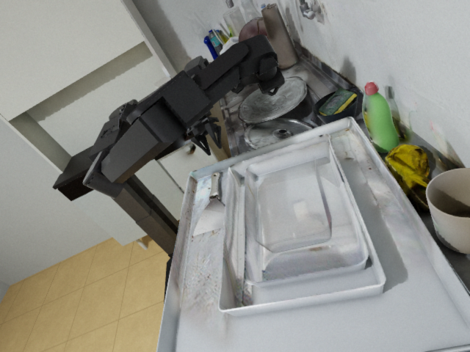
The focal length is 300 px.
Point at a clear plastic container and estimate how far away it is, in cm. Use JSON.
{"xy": [292, 191], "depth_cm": 81.9}
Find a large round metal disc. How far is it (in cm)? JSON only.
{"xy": [250, 107], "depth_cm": 141.5}
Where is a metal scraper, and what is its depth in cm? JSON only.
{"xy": [216, 222], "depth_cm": 85.7}
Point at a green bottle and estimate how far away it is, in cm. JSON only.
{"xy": [380, 113], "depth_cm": 75.6}
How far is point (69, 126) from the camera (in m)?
2.070
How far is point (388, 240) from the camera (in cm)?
61.8
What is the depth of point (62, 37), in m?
1.587
